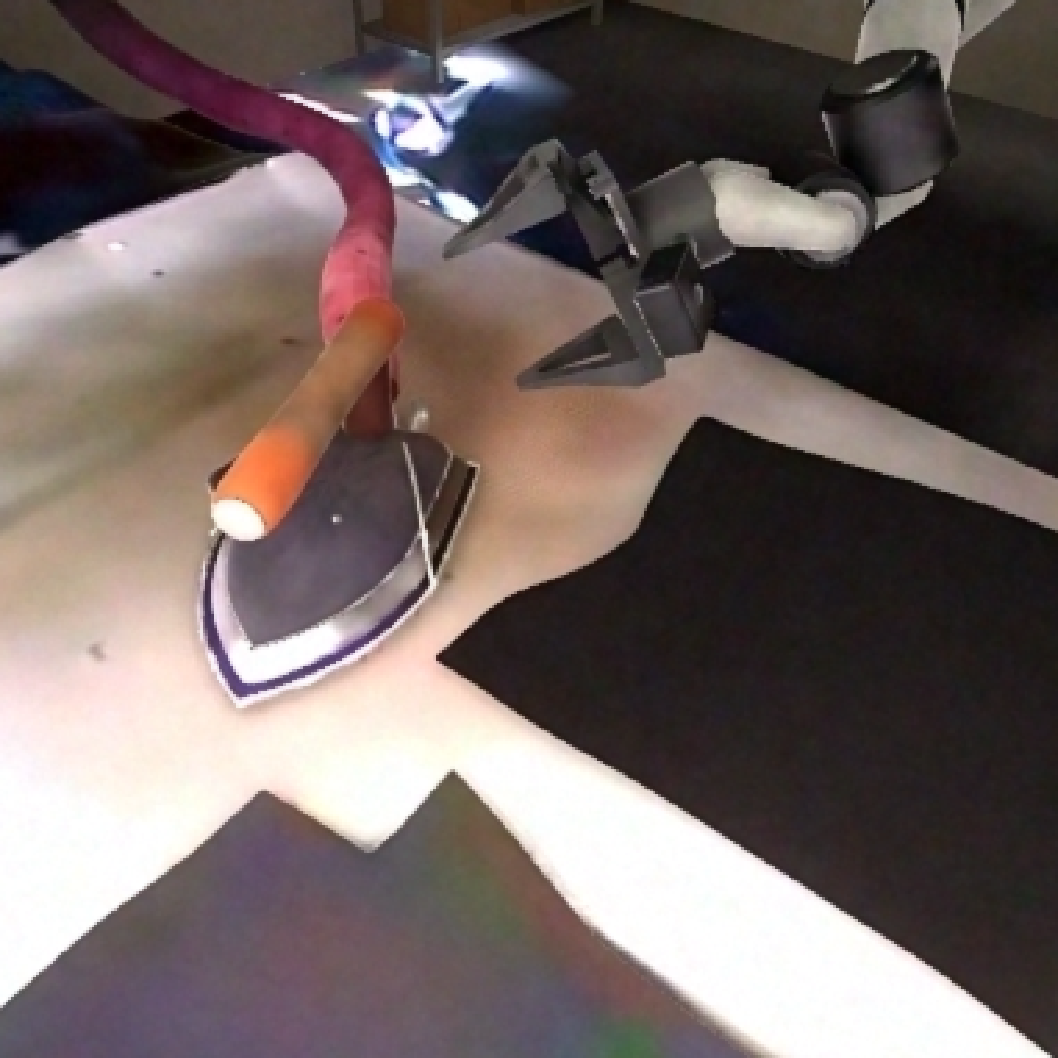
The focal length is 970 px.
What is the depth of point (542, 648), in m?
0.574
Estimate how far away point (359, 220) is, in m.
0.769
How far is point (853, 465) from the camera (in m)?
0.725
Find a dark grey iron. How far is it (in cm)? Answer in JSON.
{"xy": [317, 545], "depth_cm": 56.1}
